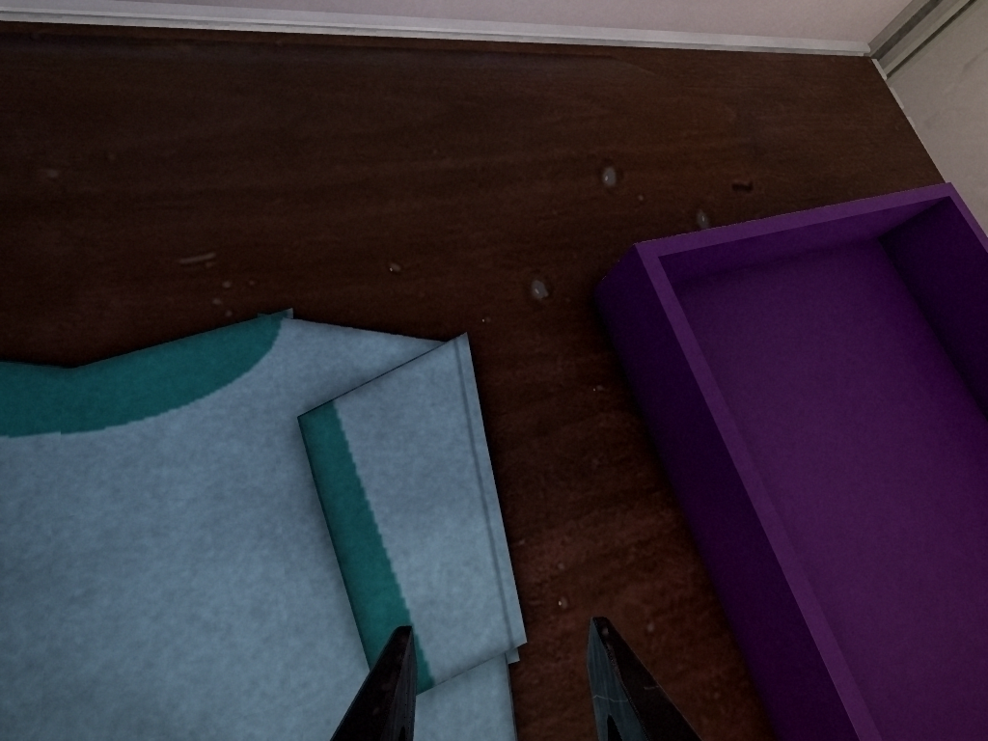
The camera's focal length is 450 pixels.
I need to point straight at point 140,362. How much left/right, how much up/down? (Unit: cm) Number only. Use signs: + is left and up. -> 12.9, 2.2
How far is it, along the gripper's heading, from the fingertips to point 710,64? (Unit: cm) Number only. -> 29.3
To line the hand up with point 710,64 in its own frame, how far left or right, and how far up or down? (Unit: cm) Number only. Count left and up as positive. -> -15.6, 15.5
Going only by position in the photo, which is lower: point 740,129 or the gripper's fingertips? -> the gripper's fingertips
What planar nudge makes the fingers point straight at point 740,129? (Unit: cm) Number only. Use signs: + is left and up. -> -16.7, 11.3
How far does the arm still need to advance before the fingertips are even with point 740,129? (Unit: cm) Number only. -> 25.9
